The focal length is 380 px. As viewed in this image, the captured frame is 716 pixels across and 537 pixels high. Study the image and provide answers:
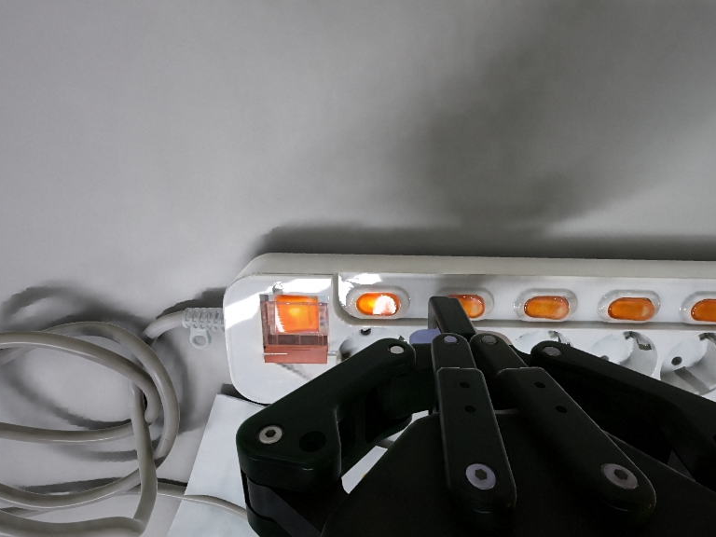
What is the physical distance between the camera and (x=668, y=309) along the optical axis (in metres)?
0.186

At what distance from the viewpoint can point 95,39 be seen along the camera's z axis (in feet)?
0.596

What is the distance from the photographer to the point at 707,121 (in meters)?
0.189

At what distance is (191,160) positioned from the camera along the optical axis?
0.653ft

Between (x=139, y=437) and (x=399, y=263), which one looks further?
(x=139, y=437)

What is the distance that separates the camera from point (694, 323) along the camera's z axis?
187 millimetres

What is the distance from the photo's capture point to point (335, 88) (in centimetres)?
18.7

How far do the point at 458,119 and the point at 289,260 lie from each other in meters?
0.111

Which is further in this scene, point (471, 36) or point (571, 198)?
point (571, 198)

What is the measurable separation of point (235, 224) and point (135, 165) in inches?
2.25

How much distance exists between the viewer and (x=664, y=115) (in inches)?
7.43

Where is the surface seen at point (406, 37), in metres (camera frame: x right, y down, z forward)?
(0.023, -0.109, 0.179)

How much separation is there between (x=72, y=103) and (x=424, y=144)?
176 millimetres

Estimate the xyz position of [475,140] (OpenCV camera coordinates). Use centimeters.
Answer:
(6.0, -6.6, 19.4)

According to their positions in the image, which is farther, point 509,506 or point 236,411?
point 236,411

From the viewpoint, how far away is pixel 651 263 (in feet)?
0.666

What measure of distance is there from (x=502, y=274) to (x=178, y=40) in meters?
0.189
